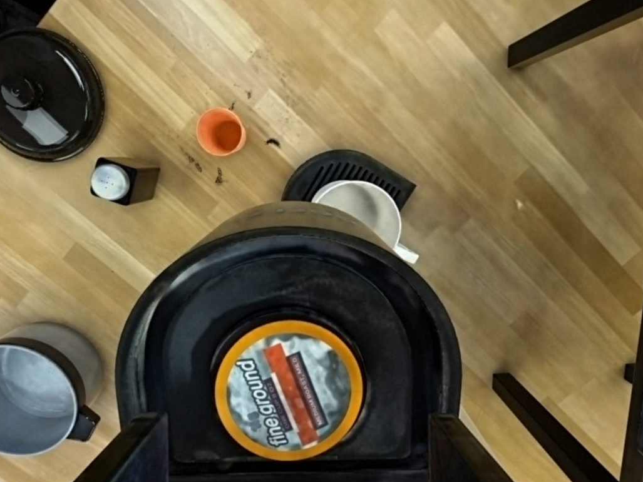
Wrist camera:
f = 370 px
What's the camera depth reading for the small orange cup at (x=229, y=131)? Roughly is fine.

The small orange cup at (x=229, y=131) sits about 36cm away.

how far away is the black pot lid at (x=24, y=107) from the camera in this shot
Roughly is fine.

The camera is 32cm from the black pot lid at (x=24, y=107).

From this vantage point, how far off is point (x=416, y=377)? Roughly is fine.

14cm, roughly.

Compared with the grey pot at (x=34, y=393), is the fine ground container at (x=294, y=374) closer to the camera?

yes

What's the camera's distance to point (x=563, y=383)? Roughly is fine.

45cm, roughly.

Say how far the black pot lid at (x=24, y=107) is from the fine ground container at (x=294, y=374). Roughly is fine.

My estimate is 36cm.

